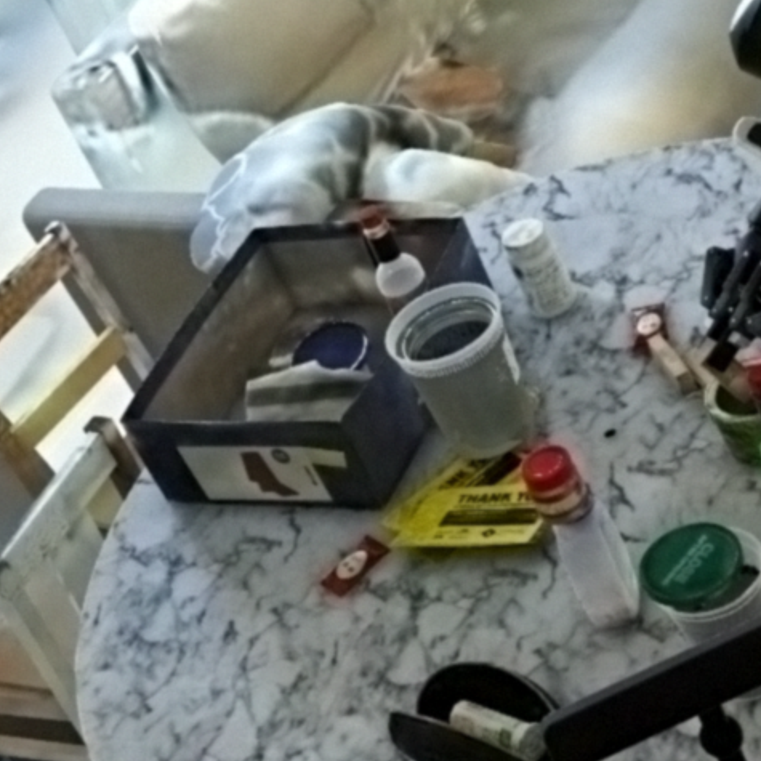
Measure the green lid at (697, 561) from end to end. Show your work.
Physical size: about 8.6 cm
Edges: (642, 589), (738, 541)
Apparent size = sqrt((738 - 642)^2 + (589 - 541)^2) = 107 px
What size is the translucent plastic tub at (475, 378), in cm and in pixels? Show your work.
Physical size: about 16.8 cm
Edges: (432, 290), (484, 457)
Apparent size = sqrt((484 - 432)^2 + (457 - 290)^2) = 175 px
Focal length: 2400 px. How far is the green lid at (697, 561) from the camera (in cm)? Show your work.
Depth = focal length * physical size / apparent size = 2400 * 8.6 / 107 = 192.9 cm
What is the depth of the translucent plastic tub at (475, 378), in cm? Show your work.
Depth = focal length * physical size / apparent size = 2400 * 16.8 / 175 = 230.4 cm
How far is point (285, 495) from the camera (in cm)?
237.4
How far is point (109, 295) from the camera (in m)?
3.39
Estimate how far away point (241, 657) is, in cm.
223.9
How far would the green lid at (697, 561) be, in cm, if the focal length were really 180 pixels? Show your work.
Depth = focal length * physical size / apparent size = 180 * 8.6 / 107 = 14.5 cm
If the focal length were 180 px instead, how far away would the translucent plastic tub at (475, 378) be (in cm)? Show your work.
Depth = focal length * physical size / apparent size = 180 * 16.8 / 175 = 17.3 cm
